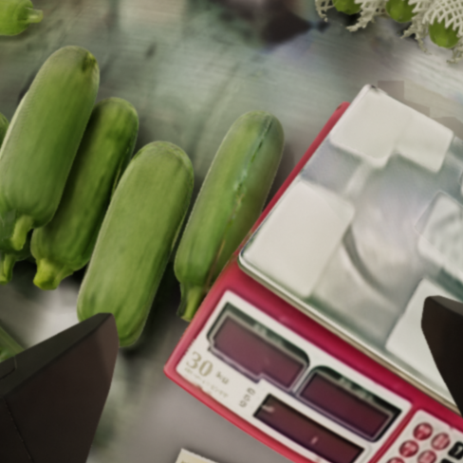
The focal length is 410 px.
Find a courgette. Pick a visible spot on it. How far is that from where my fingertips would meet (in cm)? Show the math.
Where the fingertips would meet: pixel (273, 326), depth ~ 11.0 cm
Courgette: pixel (136, 232), depth ~ 32.1 cm
Ahead = object depth - fingertip depth = 32.1 - 11.0 = 21.1 cm
Right of the fingertips ~ -9.9 cm
Down from the fingertips ~ -2.2 cm
Total distance = sqrt(ahead**2 + right**2 + down**2) = sqrt(21.1**2 + (-9.9)**2 + (-2.2)**2) = 23.4 cm
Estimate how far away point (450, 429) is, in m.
0.253
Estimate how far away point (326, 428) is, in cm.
26.9
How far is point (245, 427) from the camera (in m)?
0.281
